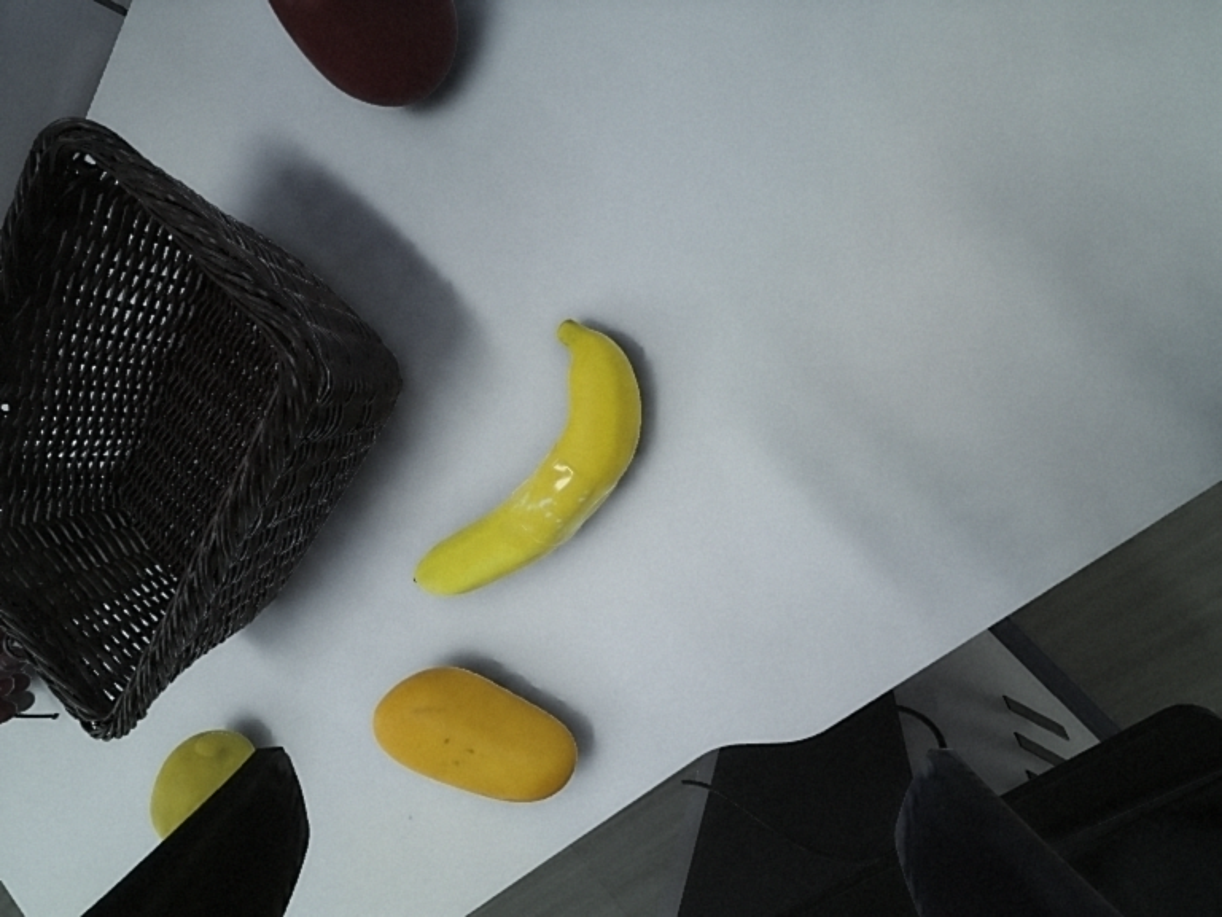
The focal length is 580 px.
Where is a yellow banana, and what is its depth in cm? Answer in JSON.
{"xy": [471, 554], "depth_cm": 30.0}
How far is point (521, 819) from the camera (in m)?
0.360
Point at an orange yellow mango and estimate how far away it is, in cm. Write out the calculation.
Pixel: (468, 717)
Opposite edges: (386, 693), (566, 783)
Size in pixels = sqrt((566 - 386)**2 + (783 - 693)**2) = 201 px
Real size ~ 11.2 cm
Distance from the camera = focal length * real size / size in pixels = 580 * 11.2 / 201 = 32.3 cm
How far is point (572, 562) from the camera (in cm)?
32.0
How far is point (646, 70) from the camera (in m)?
0.266
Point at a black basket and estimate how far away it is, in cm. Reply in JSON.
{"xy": [42, 573], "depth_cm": 37.0}
